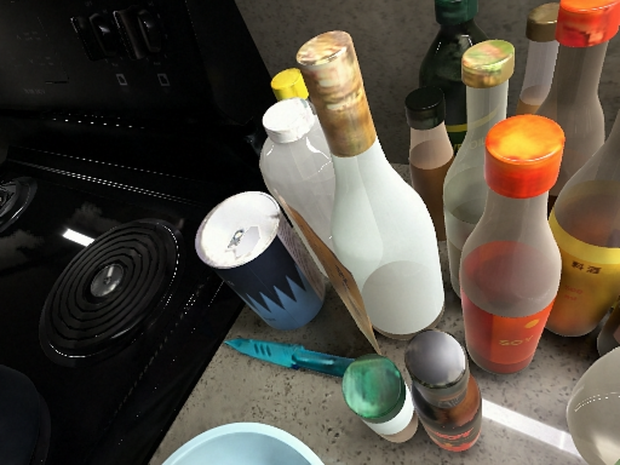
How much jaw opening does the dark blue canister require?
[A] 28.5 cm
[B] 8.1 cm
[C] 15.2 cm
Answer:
[B] 8.1 cm
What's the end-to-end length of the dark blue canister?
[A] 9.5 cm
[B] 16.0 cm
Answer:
[B] 16.0 cm
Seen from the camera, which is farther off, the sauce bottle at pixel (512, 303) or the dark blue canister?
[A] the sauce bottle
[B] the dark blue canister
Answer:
[B] the dark blue canister
